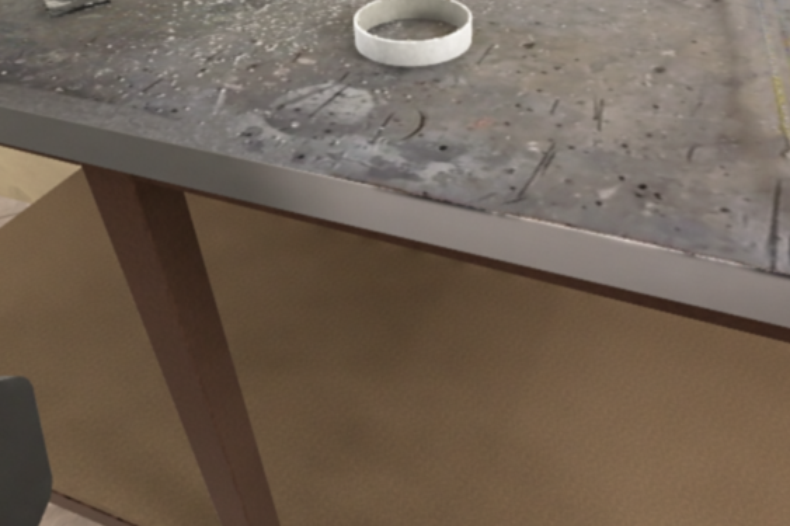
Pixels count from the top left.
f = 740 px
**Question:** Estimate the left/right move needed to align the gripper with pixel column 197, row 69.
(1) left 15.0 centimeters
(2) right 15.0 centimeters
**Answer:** (1) left 15.0 centimeters

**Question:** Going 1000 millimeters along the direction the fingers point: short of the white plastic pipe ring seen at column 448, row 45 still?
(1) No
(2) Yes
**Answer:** (1) No

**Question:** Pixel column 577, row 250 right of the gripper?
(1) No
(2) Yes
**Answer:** (2) Yes

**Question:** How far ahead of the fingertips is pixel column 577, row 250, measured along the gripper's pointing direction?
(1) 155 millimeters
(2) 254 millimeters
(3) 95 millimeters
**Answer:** (2) 254 millimeters

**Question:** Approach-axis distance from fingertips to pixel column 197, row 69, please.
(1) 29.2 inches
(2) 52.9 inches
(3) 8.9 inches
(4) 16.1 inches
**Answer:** (4) 16.1 inches

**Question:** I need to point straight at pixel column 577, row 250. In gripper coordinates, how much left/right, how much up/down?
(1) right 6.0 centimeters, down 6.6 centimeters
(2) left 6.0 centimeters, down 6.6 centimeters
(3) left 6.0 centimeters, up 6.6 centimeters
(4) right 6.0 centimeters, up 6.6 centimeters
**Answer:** (1) right 6.0 centimeters, down 6.6 centimeters

